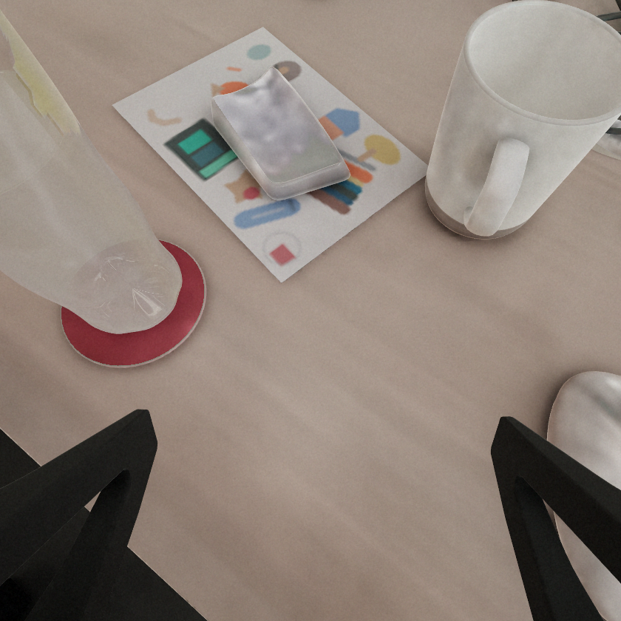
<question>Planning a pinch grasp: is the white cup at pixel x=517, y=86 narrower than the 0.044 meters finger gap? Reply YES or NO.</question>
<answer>NO</answer>
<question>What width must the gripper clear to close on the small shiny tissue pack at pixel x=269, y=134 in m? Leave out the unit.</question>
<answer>0.063</answer>
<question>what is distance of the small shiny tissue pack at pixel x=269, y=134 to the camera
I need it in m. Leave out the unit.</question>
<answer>0.293</answer>
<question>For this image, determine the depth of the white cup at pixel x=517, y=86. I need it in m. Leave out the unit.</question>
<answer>0.260</answer>
